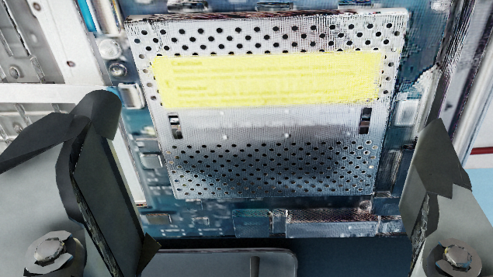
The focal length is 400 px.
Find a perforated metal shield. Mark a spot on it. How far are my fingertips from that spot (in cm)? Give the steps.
Where the fingertips would meet: pixel (272, 130), depth: about 13.4 cm
Perforated metal shield: pixel (288, 105), depth: about 12.9 cm
Ahead = object depth - fingertip depth = 12.9 - 13.4 = -0.5 cm
Right of the fingertips: about 0.5 cm
Down from the fingertips: about -0.8 cm
Straight-line distance = sqrt(ahead^2 + right^2 + down^2) = sqrt((-0.5)^2 + 0.5^2 + (-0.8)^2) = 1.1 cm
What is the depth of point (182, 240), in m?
0.214
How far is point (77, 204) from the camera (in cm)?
8.3
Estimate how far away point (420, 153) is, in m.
0.112
